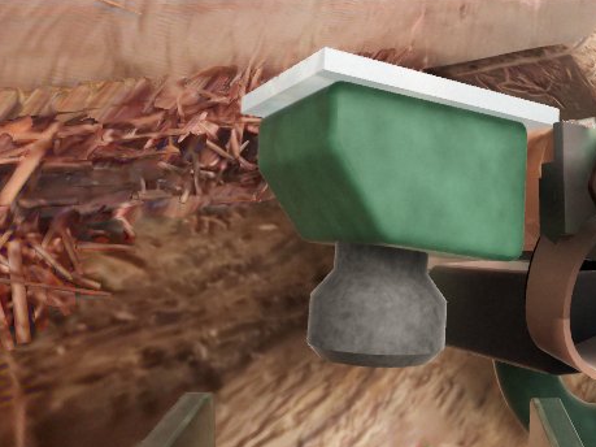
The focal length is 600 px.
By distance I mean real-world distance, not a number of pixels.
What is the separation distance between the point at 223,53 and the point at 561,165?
6.17 inches

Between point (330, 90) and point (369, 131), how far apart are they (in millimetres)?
19

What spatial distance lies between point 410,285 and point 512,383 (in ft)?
0.298

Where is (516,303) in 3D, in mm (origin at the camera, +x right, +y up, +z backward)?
(88, -33, -234)

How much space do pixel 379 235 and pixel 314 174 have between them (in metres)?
0.034

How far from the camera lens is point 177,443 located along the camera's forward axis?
13.4 cm

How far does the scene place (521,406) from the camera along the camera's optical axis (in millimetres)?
272

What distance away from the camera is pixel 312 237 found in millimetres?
260

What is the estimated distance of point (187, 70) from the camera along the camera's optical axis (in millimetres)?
274

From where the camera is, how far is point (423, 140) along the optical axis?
20.7 cm

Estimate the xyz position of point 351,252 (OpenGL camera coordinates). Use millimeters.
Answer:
(21, -11, -231)

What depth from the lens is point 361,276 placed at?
0.226 meters

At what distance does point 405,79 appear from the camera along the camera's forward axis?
19.9 centimetres

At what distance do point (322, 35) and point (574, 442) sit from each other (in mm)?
247

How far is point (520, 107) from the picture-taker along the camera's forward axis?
0.217m

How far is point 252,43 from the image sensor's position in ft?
0.939

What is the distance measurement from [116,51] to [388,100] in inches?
4.23

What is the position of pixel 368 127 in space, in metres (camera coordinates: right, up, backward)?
(0.024, 0.032, -0.200)
